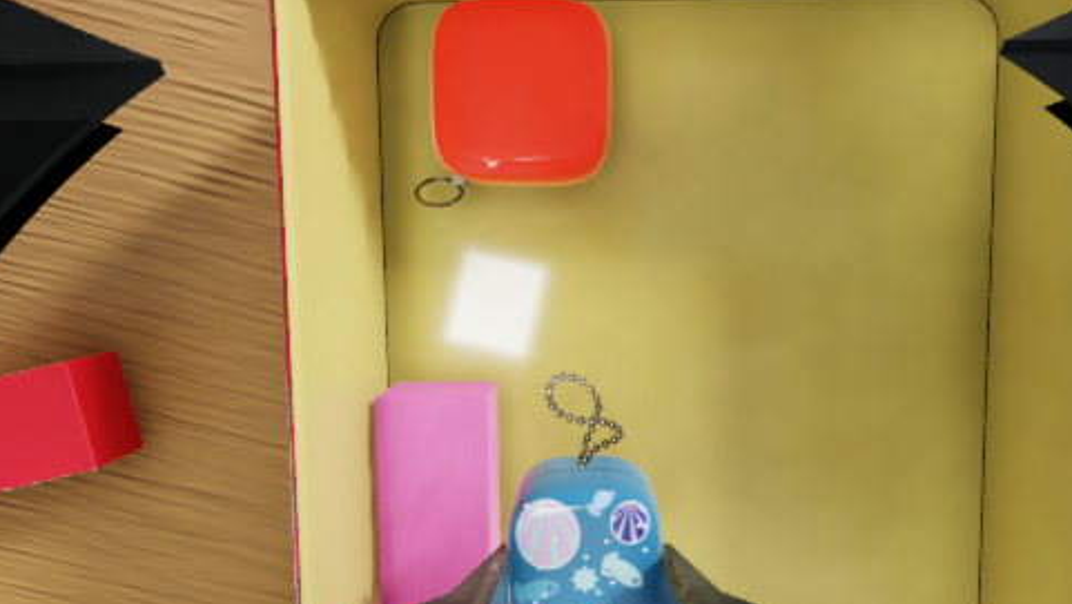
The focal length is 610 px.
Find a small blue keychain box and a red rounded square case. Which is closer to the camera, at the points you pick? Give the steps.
Small blue keychain box: pixel (578, 562), depth: about 12.0 cm
Red rounded square case: pixel (504, 117), depth: about 15.4 cm
Compare the depths: 12.0 < 15.4
Closer: small blue keychain box
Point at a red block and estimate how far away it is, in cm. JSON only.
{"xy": [92, 397], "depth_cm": 16.8}
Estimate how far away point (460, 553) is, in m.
0.163
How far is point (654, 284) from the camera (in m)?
0.176
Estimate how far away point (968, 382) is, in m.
0.177
